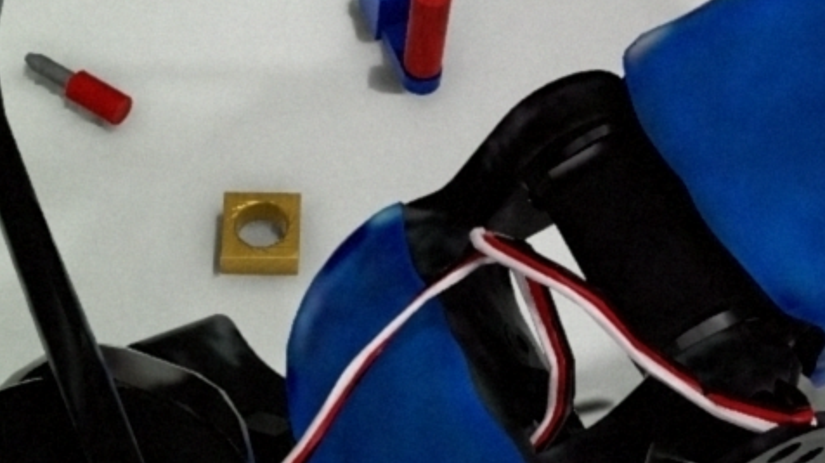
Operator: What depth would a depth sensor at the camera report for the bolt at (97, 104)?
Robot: roughly 0.438 m
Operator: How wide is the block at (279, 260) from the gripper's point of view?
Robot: roughly 0.022 m
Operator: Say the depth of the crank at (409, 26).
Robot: roughly 0.444 m
